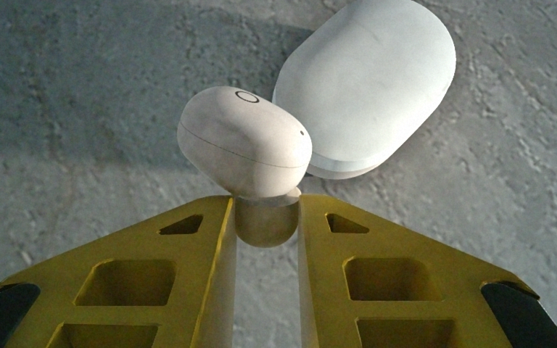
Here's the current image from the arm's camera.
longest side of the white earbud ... 0.026 m
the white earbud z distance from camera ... 0.089 m
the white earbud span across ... 0.016 m
